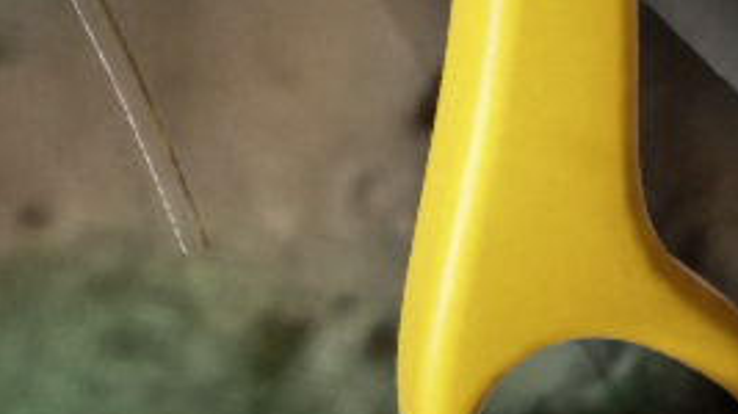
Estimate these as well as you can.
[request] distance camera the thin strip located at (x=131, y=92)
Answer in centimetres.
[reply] About 8.0 centimetres.
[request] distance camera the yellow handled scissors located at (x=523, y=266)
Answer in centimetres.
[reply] About 7.4 centimetres.
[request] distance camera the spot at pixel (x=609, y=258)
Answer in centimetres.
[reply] About 7.5 centimetres.
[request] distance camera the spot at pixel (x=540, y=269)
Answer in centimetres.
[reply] About 7.4 centimetres.
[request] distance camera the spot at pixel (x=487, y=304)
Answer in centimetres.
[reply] About 7.5 centimetres.
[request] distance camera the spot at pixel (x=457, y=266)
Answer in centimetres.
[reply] About 7.4 centimetres.
